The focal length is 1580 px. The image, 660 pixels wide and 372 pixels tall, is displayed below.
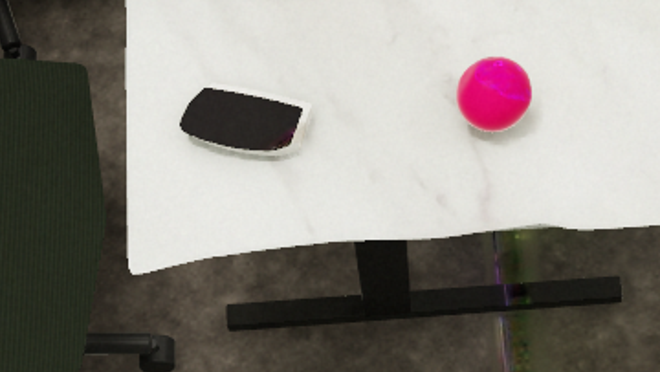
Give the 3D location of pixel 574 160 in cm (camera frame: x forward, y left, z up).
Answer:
(158.7, -24.8, 2.6)

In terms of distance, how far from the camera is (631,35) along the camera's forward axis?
1.648 meters

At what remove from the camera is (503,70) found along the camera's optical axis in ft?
5.098

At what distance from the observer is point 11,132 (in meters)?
1.977

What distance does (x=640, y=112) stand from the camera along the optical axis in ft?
5.270

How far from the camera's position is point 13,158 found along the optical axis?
6.432 ft

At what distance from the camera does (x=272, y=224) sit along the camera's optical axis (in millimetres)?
1579

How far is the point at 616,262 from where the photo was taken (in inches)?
90.31

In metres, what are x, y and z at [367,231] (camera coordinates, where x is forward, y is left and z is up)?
(1.568, -0.037, -0.046)

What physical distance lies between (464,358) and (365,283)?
0.671 feet

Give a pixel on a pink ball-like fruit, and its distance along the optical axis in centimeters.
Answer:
[495,92], 154.7 centimeters

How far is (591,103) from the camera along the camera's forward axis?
5.299ft
